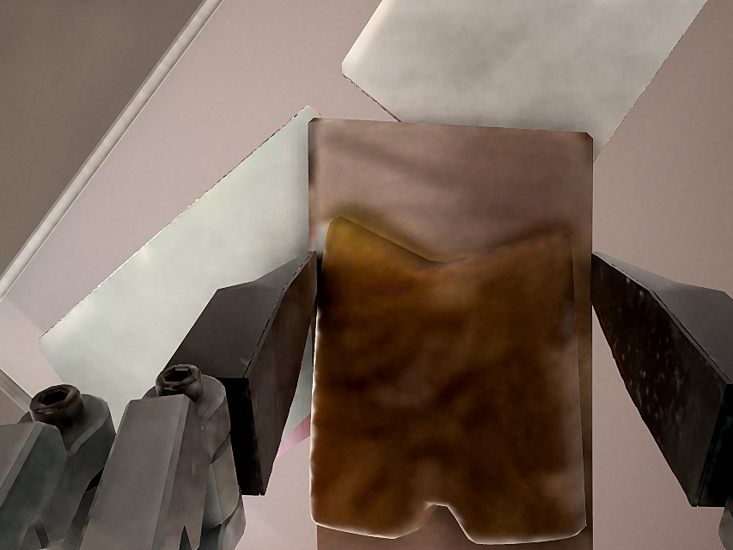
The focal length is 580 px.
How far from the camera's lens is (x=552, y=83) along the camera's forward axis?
0.127 metres

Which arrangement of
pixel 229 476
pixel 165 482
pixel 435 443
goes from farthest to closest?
pixel 435 443 → pixel 229 476 → pixel 165 482

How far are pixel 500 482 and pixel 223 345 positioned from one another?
2.73 inches

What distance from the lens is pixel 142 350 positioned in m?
0.141

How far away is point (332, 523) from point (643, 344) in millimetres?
76

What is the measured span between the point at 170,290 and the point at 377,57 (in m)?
0.073

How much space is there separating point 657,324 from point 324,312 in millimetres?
64

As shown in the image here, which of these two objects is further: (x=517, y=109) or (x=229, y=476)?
(x=517, y=109)

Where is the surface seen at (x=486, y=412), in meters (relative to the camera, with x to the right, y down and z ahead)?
(0.025, 0.028, 0.118)

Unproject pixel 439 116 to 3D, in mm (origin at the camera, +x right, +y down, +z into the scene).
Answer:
(17, -36, 131)

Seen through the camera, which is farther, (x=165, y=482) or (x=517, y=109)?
(x=517, y=109)

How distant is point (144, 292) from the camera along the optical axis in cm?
14.0

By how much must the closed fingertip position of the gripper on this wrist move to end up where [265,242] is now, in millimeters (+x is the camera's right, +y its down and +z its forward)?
(-43, -4, 5)

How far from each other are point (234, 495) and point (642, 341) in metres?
0.069

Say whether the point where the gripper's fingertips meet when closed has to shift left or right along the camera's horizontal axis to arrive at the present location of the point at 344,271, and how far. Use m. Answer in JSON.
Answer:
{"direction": "left", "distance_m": 0.024}

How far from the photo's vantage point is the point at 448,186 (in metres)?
0.126

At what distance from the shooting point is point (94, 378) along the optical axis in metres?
0.142

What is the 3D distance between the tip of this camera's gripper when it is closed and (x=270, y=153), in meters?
0.049

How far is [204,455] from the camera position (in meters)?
0.063

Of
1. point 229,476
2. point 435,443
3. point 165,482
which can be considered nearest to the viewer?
point 165,482

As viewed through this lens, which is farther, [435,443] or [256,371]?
[435,443]

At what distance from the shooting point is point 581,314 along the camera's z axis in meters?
0.125

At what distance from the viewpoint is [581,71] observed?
0.412 feet

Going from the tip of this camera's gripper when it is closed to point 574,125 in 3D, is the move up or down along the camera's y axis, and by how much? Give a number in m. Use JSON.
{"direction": "up", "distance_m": 0.029}

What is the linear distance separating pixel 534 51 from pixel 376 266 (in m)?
0.059

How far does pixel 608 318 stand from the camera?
0.369 feet

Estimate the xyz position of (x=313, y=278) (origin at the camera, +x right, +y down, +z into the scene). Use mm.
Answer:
(-11, 1, 125)
